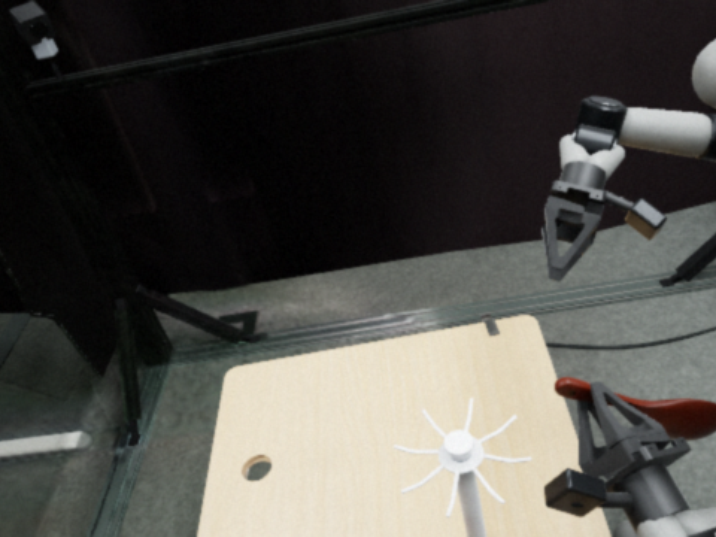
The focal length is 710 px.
Distance of the white hook stand at (464, 458) relative to the point at (615, 227) in m? A rough figure will do. That's roughly 2.0 meters.
between the point at (284, 322) and the white hook stand at (464, 458) which is further from camera The more distant is the point at (284, 322).
Give the depth of the point at (322, 404) relative to the camera. In m, please. A rough figure will do. Around 1.2 meters.
How far is the point at (322, 404) from the point at (470, 364) in m? A rough figure will do. Just about 0.3 meters.
Tell me how far into the scene the point at (24, 521) sits, measured from the camera. In m, please. A rough figure will do. It's 2.0 meters away.
Can you tell how far the point at (470, 364) is from the camera in m? A rough figure will do. I'd estimate 1.2 meters.
